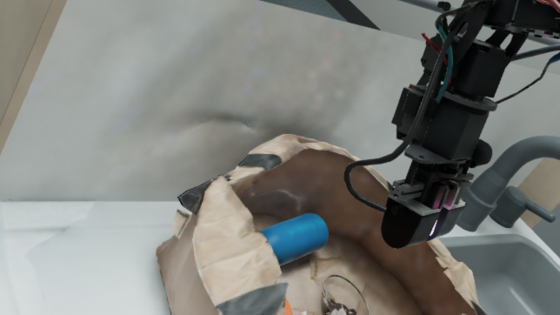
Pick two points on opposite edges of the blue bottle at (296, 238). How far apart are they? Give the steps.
True span ≈ 3.3 cm
Edge pixels: (289, 219), (304, 255)
Span in pixels = sqrt((304 - 289)^2 + (255 - 219)^2) = 39 px
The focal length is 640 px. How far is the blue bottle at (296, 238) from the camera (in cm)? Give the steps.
Depth = focal length * true span / span in pixels = 640 * 3.3 / 39 = 54.2 cm
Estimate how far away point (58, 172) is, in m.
0.470
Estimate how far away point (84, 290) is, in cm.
43.5
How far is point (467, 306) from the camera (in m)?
0.537
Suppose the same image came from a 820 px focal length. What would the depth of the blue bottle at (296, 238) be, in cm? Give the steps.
Depth = focal length * true span / span in pixels = 820 * 3.3 / 39 = 69.4 cm
